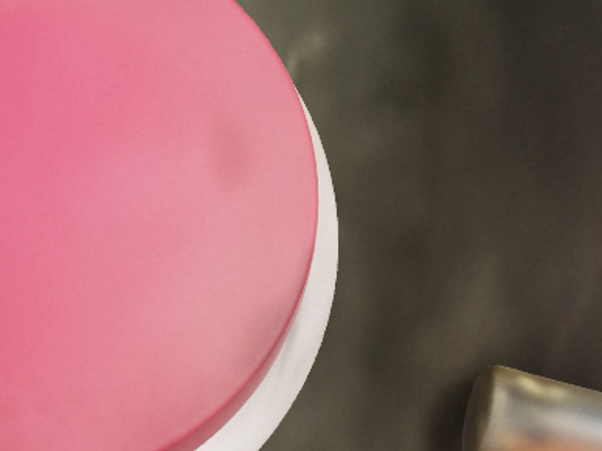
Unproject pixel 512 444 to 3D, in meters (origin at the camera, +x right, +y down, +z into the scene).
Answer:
(0.051, 0.053, 0.406)

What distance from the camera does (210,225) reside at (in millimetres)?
272

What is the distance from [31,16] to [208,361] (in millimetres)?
65

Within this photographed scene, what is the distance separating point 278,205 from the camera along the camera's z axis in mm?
275

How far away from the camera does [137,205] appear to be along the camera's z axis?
270mm

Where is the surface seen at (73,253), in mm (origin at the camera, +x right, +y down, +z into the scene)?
(-36, 4, 266)

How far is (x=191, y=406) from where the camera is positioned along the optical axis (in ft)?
0.864

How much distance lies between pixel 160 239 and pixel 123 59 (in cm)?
3.2

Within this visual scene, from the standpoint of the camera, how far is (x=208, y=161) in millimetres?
275

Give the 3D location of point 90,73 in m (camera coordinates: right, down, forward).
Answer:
(-0.035, -0.025, 0.275)

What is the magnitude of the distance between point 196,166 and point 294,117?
19mm

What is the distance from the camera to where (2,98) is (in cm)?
27.1

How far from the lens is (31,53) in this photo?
27.5 cm

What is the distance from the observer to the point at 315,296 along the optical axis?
0.296 m

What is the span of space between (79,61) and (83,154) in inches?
0.64

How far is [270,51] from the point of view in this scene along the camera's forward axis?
0.283 meters
